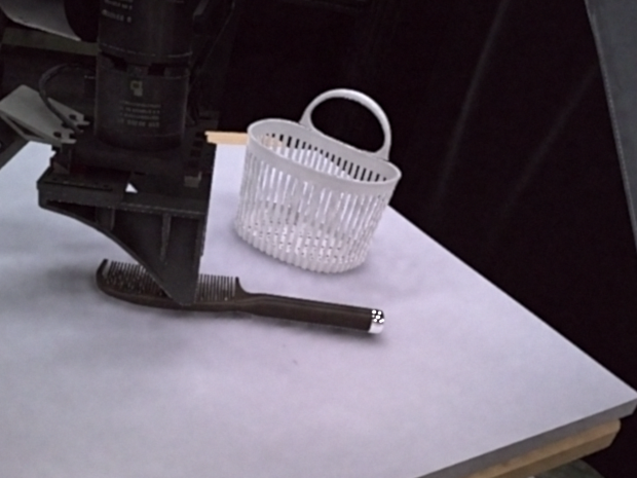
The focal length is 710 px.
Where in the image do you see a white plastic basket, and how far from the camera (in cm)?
(248,218), 62.8 cm

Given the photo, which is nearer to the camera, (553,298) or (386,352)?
(386,352)

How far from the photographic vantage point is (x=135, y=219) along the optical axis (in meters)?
0.452

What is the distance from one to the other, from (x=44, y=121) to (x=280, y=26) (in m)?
1.403

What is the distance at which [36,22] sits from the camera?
0.455m

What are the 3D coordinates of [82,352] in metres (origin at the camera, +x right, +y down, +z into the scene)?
(-0.148, 0.071, 0.447)

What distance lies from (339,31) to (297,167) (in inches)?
54.63

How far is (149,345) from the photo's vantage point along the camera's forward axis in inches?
18.53

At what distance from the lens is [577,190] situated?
1416mm

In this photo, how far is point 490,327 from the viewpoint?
0.617 meters

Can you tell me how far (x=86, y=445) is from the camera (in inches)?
14.99

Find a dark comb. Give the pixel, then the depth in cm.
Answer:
(259,300), 52.6 cm

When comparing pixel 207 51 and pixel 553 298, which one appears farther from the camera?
pixel 207 51

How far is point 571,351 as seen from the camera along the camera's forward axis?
0.619 m

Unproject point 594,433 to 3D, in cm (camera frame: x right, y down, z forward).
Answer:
(21.5, 15.1, 55.6)

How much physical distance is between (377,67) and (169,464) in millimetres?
1492

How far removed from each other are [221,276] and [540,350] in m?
0.277

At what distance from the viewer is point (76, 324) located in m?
0.470

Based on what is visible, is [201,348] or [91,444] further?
[201,348]
